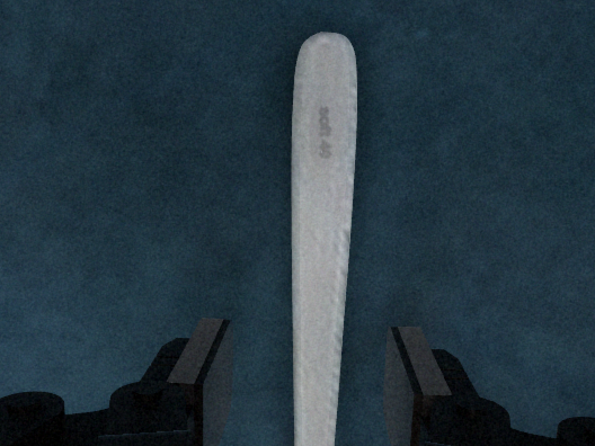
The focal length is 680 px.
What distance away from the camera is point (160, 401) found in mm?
109

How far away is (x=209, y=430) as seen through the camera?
12.6cm

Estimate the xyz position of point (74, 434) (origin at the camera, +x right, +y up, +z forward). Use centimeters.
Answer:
(-3.6, -3.4, 10.8)

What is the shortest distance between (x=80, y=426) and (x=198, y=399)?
0.066 feet

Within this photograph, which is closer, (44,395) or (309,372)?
(44,395)

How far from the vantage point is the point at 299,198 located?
0.16 meters

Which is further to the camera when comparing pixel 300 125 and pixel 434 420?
pixel 300 125

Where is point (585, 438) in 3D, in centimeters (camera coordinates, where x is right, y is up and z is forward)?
(4.3, -3.2, 10.2)

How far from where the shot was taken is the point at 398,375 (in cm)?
13.5

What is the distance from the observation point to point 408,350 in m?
0.14

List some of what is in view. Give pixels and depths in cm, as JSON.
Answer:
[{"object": "long slim rod", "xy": [320, 72], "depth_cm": 15.6}]

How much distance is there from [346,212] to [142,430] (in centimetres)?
7.9

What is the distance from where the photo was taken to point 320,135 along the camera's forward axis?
0.522 ft

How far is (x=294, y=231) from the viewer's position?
164 millimetres

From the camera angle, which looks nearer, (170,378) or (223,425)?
(170,378)

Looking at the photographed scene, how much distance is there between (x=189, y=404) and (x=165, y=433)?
0.096 ft

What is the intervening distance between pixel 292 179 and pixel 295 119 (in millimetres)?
14

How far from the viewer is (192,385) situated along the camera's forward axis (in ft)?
0.39
